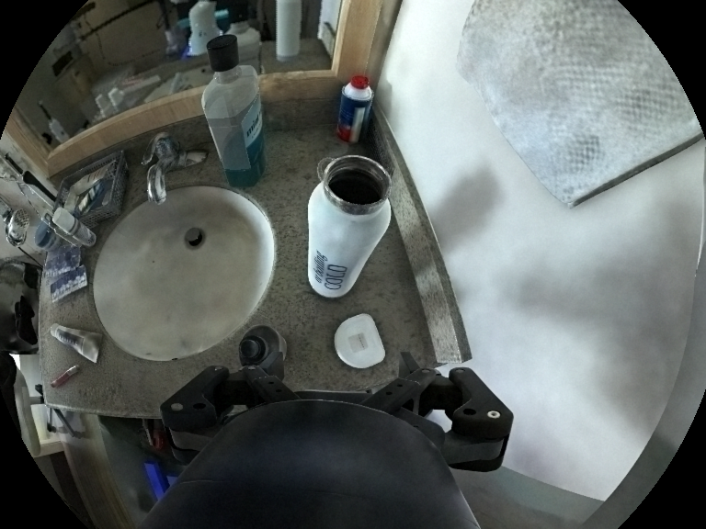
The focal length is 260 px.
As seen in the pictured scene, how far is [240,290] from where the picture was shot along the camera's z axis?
0.505m

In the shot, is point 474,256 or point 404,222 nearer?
point 474,256

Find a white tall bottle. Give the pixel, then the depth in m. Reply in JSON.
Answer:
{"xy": [364, 191], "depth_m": 0.241}

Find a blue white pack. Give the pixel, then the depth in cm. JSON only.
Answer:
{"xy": [63, 288], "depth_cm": 29.5}

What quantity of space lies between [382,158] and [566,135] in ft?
1.226

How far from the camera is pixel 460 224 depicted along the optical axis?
0.323 metres

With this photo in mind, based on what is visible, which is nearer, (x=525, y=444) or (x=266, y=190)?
(x=525, y=444)

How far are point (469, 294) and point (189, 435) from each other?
0.340 m

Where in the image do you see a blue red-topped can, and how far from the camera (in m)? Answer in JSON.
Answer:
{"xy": [356, 113], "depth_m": 0.446}

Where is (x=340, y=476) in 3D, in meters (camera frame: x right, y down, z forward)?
(-0.002, 0.033, 0.030)

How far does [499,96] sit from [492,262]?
0.192 m

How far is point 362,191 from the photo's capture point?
0.242 metres

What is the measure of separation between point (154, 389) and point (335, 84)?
0.654 meters

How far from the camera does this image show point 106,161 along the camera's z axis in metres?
0.365

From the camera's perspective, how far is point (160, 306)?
0.461 metres

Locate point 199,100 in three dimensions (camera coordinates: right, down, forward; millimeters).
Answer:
(-295, -316, 365)

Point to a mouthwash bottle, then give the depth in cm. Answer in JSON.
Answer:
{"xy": [229, 92], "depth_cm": 27.0}

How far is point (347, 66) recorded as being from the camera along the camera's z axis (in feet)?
1.296

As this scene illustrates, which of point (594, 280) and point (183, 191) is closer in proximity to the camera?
point (594, 280)

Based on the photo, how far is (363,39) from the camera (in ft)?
1.122

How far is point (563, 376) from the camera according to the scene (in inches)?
6.89
